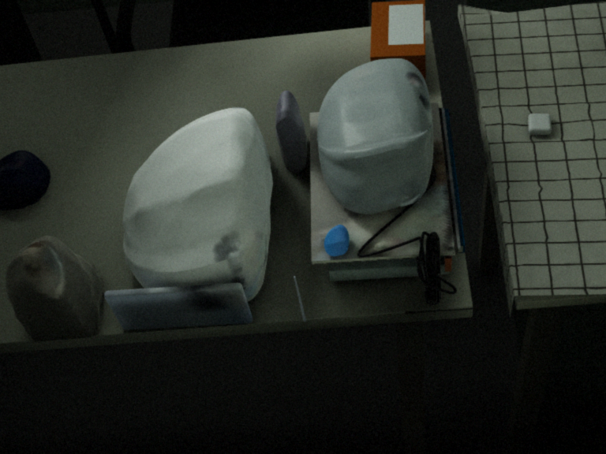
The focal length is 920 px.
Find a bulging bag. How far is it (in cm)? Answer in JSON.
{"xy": [353, 149], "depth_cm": 132.8}
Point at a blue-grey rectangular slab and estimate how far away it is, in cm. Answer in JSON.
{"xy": [192, 302], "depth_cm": 133.0}
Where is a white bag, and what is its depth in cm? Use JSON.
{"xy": [182, 217], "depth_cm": 131.1}
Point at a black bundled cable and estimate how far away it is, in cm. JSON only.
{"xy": [432, 266], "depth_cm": 132.7}
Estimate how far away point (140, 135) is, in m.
1.623
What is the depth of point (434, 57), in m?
1.641
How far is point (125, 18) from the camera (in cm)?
188.7
